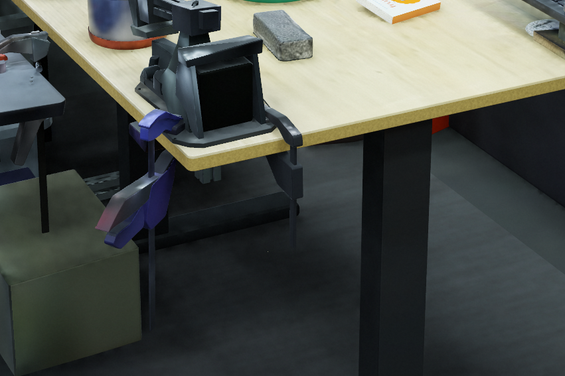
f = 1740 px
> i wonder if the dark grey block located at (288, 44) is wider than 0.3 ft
no
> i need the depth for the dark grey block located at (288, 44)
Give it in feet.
8.0 ft
